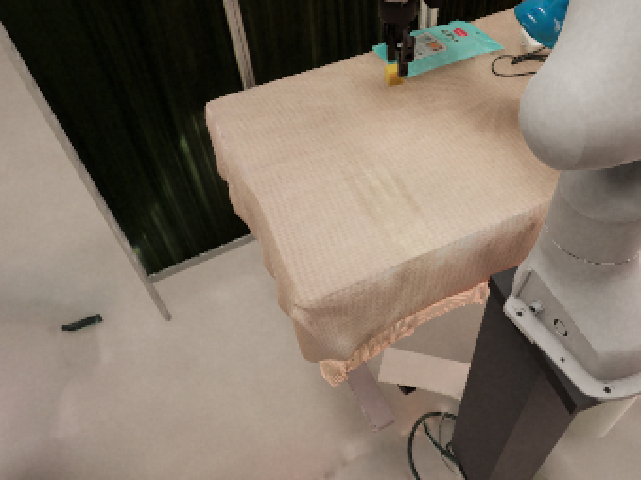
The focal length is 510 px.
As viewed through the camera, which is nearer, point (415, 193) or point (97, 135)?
point (415, 193)

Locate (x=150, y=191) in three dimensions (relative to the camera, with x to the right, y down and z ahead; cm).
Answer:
(-42.9, -12.6, 128.8)

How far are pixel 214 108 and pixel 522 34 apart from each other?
74.8 cm

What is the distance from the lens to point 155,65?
106.7 cm

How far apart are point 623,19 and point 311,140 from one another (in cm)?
67.6

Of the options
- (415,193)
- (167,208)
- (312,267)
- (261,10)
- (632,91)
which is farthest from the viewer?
(167,208)

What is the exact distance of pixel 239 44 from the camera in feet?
3.639

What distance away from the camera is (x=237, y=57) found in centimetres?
113.4

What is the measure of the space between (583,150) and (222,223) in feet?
3.858

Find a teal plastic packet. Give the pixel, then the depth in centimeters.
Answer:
[445,51], 114.6 centimeters

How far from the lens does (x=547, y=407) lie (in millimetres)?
842

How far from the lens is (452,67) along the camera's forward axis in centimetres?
113.8

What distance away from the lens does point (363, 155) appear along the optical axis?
96.9 centimetres

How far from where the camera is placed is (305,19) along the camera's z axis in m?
1.137

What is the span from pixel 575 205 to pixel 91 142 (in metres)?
0.997

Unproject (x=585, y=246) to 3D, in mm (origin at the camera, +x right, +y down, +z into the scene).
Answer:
(299, 6, 563)

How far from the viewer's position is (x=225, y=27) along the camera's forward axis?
1.073 meters

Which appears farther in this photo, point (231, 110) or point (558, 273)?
point (231, 110)
